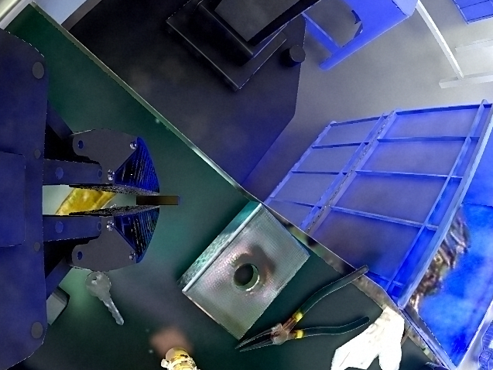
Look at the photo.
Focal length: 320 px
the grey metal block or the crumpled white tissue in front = The grey metal block.
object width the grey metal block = 10.3 cm.
